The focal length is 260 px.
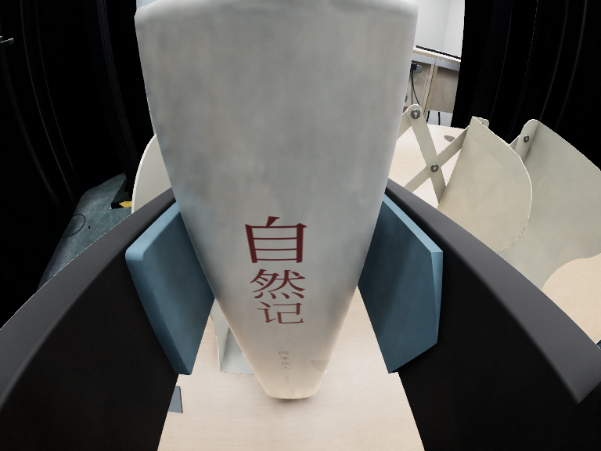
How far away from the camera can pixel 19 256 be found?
2.071 feet

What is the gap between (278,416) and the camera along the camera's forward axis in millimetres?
156

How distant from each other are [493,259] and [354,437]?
0.624ft

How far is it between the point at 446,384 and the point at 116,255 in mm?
48

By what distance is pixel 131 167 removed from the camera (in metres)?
1.198

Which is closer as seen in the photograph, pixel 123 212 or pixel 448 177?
pixel 448 177

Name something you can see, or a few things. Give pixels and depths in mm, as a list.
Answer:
- white hardcover book (259, 194): 38 mm

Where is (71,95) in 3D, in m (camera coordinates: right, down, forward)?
(-1.274, -0.725, 0.923)

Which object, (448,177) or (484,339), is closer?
(484,339)

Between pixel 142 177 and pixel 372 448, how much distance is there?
0.709 ft

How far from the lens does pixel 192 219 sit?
4.3 centimetres

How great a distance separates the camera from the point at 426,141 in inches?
7.88

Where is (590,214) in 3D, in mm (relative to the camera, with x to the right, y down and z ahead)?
(249, -9, 123)

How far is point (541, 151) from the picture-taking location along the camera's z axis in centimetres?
17.7

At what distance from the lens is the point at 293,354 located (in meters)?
0.086

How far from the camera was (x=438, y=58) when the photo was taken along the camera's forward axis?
1.279m

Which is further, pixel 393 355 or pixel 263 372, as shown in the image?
pixel 263 372

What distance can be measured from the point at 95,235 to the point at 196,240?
144.6 cm
